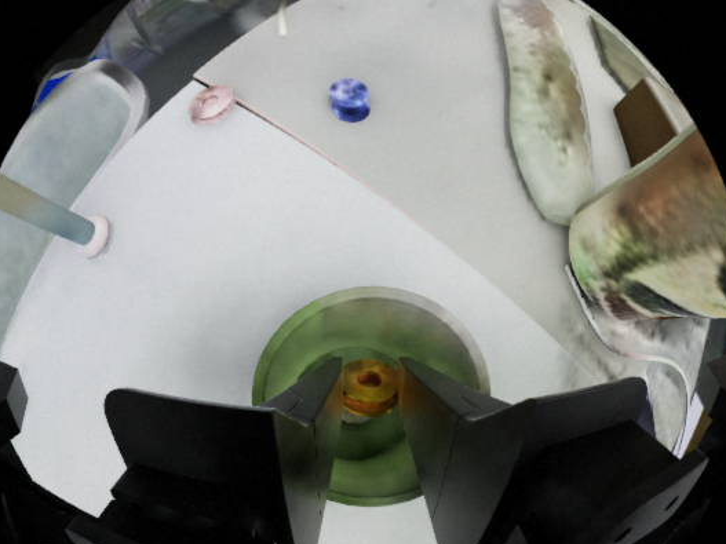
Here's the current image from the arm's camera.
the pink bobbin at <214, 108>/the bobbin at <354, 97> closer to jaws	The bobbin.
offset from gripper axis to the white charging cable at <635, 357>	191 mm right, then 29 mm down.
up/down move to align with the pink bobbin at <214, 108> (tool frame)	131 mm up.
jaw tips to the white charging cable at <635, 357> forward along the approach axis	34 mm.
